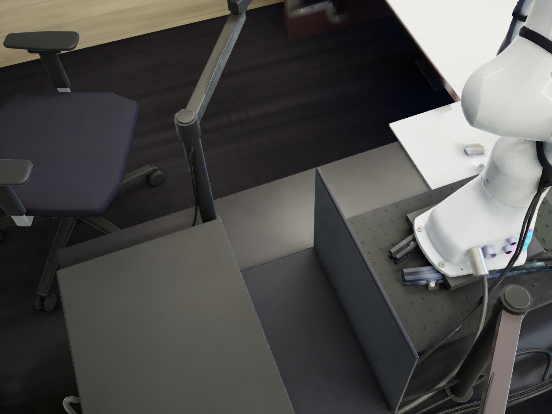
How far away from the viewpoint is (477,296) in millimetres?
1141

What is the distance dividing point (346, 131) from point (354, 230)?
1403mm

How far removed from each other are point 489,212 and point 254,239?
45.6 cm

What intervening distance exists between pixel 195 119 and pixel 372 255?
0.445m

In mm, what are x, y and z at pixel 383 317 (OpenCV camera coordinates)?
(157, 162, 899)

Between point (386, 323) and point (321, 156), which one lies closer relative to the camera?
point (386, 323)

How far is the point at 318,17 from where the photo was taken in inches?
112.74

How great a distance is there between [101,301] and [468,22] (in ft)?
4.420

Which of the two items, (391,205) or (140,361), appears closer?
(140,361)

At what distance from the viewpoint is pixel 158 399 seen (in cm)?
97.7

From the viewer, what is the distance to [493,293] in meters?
1.143

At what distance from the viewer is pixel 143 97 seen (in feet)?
9.007

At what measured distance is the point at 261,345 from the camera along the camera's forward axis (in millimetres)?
1021

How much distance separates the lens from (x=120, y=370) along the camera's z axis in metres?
1.006

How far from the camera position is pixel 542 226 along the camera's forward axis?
4.007 feet

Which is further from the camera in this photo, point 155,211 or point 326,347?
point 155,211

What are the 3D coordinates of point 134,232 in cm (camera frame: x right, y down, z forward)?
(-29.2, 5.3, 126.8)
